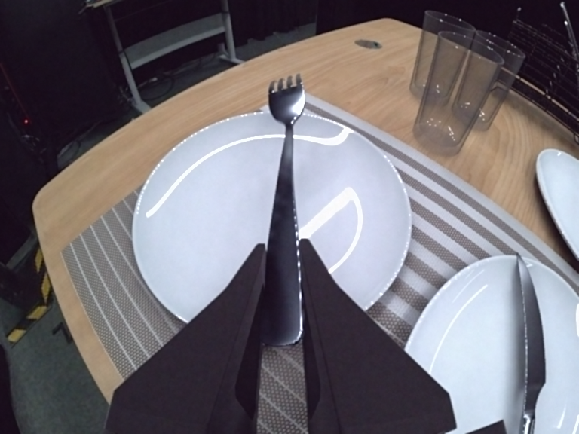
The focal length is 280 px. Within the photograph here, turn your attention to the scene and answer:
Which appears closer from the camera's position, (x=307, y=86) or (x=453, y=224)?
(x=453, y=224)

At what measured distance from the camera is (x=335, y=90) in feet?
1.01

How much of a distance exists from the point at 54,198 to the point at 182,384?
0.975ft

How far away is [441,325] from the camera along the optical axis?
5.60 inches

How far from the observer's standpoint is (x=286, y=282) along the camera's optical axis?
0.315 ft

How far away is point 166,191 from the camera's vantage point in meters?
0.20

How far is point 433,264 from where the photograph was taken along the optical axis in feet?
0.58

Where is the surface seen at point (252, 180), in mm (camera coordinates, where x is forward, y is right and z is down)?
(215, -29, -29)

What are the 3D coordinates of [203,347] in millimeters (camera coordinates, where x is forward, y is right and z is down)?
(49, -17, 26)

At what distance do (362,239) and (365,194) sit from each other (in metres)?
0.04

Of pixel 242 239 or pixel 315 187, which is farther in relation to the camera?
pixel 315 187

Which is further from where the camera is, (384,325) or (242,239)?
(242,239)

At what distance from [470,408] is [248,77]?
1.317ft

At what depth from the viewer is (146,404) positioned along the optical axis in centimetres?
3.4

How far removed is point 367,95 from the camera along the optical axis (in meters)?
0.30

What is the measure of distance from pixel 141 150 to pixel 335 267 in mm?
223

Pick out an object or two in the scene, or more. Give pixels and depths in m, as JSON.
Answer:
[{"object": "black wire cutlery basket", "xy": [538, 97], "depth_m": 0.293}, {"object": "table knife", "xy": [539, 368], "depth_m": 0.106}, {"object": "metal utensil", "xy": [290, 105], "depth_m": 0.171}, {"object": "clear glass", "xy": [446, 97], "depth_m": 0.193}]

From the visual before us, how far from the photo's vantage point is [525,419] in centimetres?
8.9
